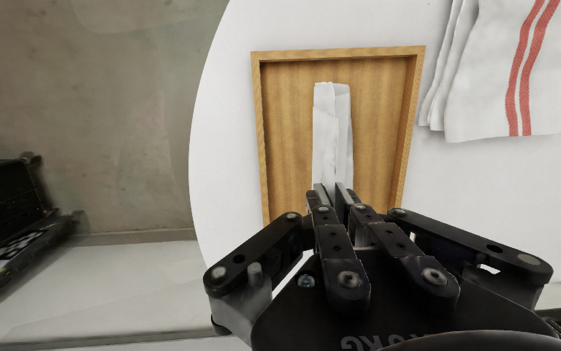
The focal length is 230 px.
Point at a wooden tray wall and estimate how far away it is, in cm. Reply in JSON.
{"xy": [356, 50], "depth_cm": 23.1}
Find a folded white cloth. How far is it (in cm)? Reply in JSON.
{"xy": [331, 107], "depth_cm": 16.2}
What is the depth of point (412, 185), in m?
0.314
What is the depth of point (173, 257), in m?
0.962
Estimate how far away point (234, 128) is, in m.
0.276
